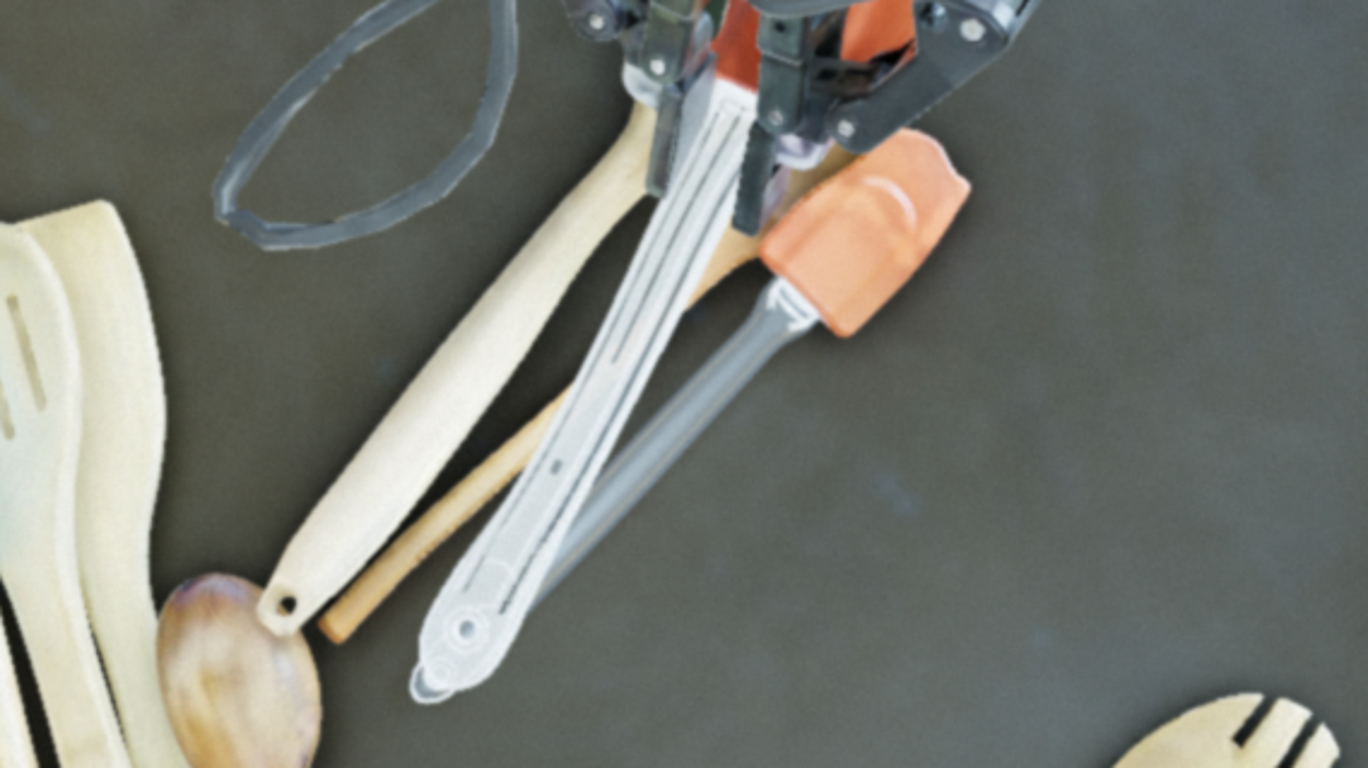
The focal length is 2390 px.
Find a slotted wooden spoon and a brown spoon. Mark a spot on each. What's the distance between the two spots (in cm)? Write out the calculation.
Slotted wooden spoon: pixel (90, 742), depth ~ 67.1 cm
Brown spoon: pixel (210, 665), depth ~ 67.1 cm
Offset across the image ~ 4.0 cm
Depth offset = 67.1 - 67.1 = 0.0 cm
Total distance = sqrt(offset across the image**2 + depth offset**2) = sqrt(4.0**2 + 0.0**2) = 4.0 cm
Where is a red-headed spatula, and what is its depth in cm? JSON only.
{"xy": [892, 232], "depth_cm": 70.4}
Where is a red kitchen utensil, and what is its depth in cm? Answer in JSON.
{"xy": [547, 487], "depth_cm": 61.9}
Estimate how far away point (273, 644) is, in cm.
67.8
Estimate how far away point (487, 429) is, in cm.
70.7
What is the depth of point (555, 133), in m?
0.732
